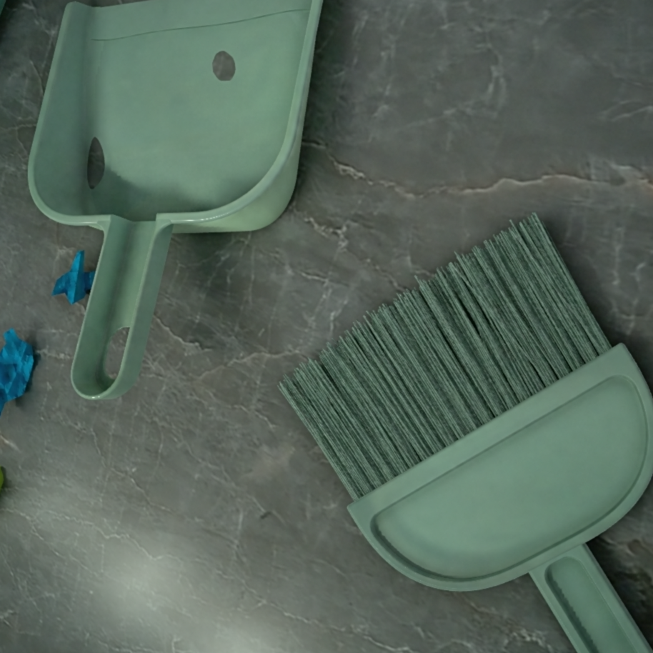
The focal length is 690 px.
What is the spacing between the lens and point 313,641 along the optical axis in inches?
11.17

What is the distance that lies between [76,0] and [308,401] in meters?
0.251

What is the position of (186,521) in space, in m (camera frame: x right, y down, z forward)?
(-0.063, 0.088, 0.311)

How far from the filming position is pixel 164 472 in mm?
318

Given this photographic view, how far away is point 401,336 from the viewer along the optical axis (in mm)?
283

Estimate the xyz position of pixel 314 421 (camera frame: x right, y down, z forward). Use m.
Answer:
(-0.005, 0.040, 0.288)

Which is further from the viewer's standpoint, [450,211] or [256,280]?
[256,280]

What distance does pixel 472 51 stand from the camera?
28.6cm

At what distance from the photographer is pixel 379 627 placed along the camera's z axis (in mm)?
274

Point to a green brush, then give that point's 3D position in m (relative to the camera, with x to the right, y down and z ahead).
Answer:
[457,534], at (0.050, 0.079, 0.260)

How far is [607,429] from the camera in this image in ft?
0.804

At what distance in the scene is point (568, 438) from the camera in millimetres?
250

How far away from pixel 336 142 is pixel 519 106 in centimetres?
7.8

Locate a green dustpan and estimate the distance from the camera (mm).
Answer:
(128, 100), 346 mm

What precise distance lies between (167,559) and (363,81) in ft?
0.755

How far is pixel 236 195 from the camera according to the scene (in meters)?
0.319

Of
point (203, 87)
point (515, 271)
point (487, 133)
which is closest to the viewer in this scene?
point (515, 271)

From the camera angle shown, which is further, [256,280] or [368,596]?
[256,280]

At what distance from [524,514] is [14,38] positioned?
35.6 centimetres
